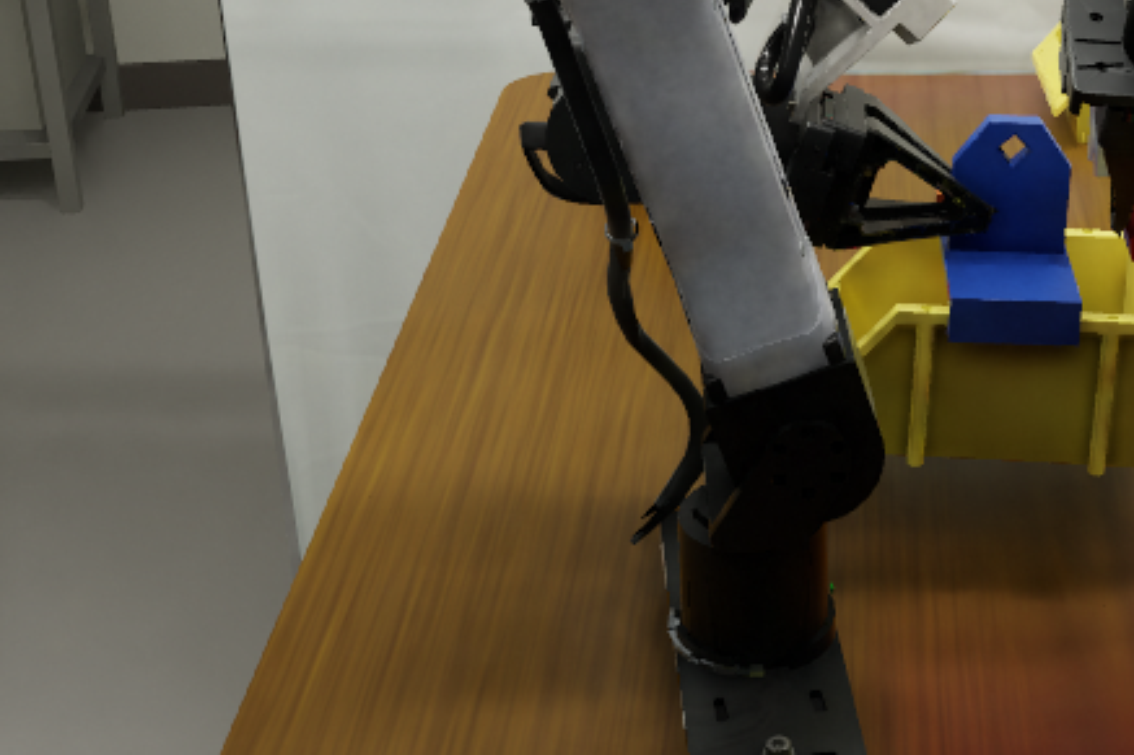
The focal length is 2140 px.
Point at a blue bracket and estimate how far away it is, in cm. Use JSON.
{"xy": [1000, 286], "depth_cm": 98.6}
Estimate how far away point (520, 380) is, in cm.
118.5
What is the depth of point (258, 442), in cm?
260.2
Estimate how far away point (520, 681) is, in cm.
93.4
